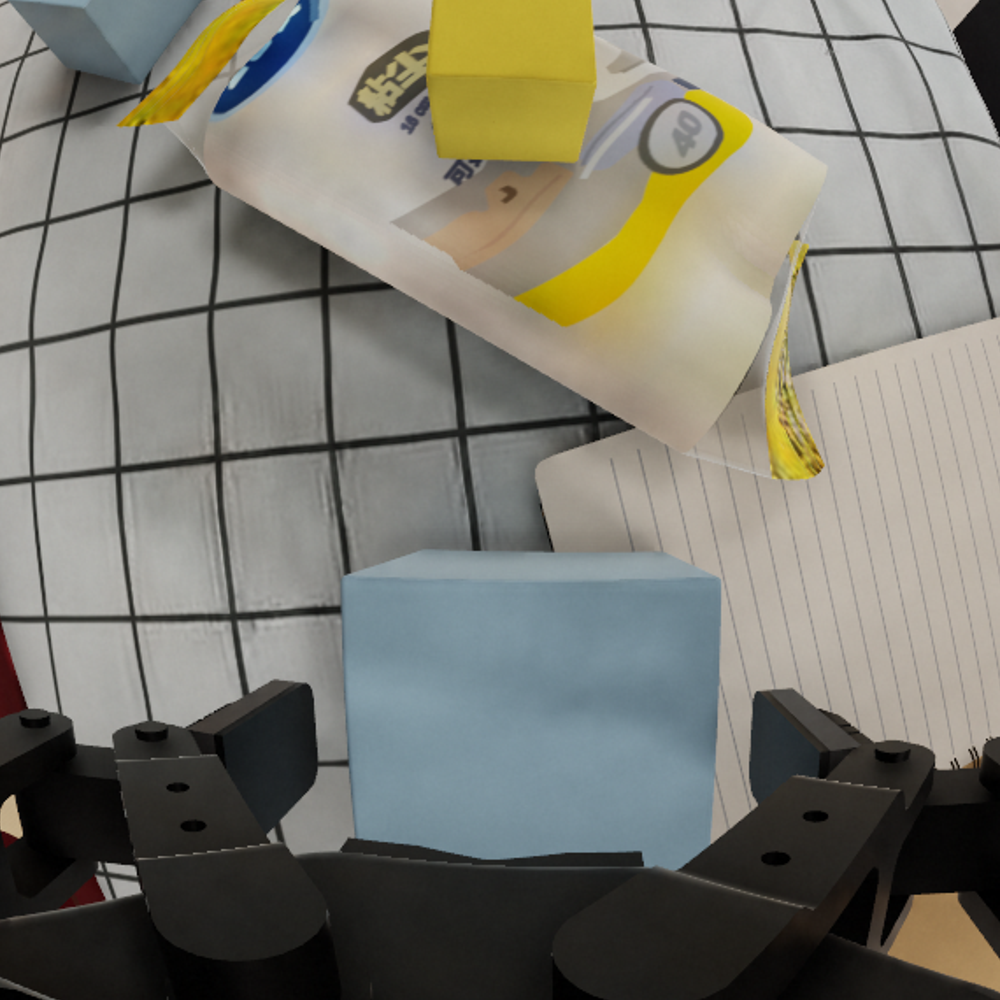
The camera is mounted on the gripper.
I want to know the distance between the gripper fingertips and the white package at (x=720, y=197).

0.133 metres

If the hand keeps moving straight where it points, how far until the fingertips are level with pixel (x=797, y=20)?

0.076 metres

How much should the hand move in the plane normal to the approach direction to point right at pixel (x=767, y=655)?

right by 0.065 metres, up by 0.000 metres

My fingers vs pixel (x=797, y=20): how far apart, left to right?

right by 0.098 metres

How far in front of the tool tip does pixel (x=767, y=655) sit along the approach axis, ignoring sideways offset?

0.062 metres

